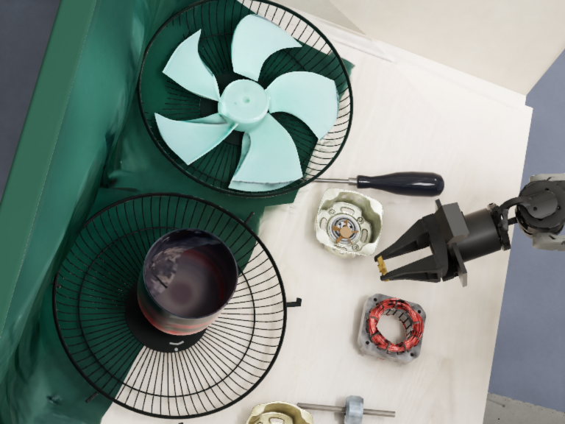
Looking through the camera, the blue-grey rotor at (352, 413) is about 2.0 metres away.
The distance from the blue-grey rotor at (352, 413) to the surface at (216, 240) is 0.3 metres.
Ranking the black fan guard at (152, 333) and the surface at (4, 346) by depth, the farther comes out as the black fan guard at (152, 333).
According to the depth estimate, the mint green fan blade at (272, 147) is 2.1 metres from the camera.
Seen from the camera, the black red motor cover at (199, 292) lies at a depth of 2.0 metres.
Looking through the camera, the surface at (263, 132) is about 2.2 metres away.
